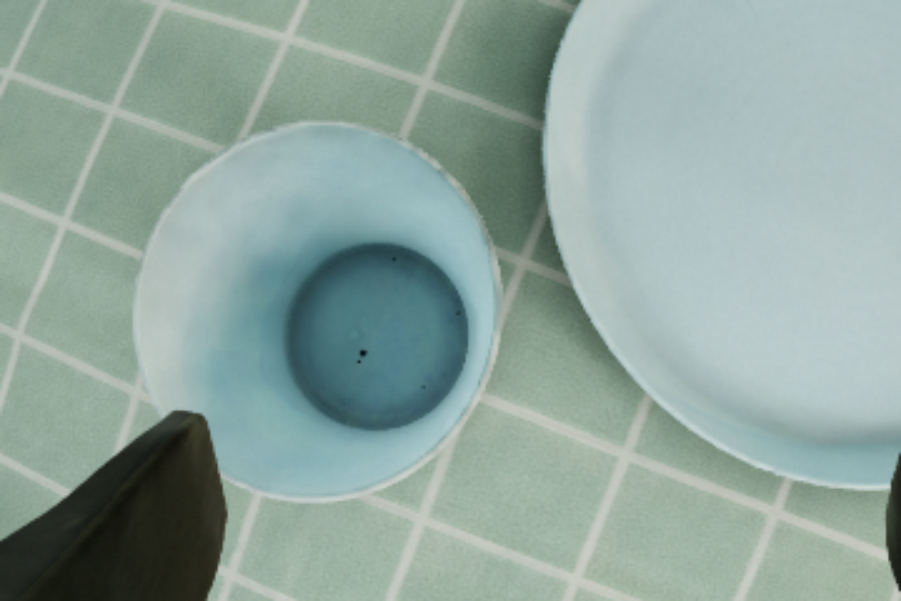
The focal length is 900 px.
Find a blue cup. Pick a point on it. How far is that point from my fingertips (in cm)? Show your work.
Where the fingertips would meet: at (557, 457), depth ≈ 12.8 cm
Blue cup: at (354, 374), depth ≈ 24.8 cm
Forward = object depth - fingertip depth = 24.8 - 12.8 = 12.0 cm
Right of the fingertips ≈ -5.2 cm
Down from the fingertips ≈ -1.1 cm
Distance = √(forward² + right² + down²) = √(12.0² + (-5.2)² + (-1.1)²) = 13.1 cm
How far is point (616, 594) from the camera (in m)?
0.248
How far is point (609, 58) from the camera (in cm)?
24.7
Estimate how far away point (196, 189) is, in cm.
17.4
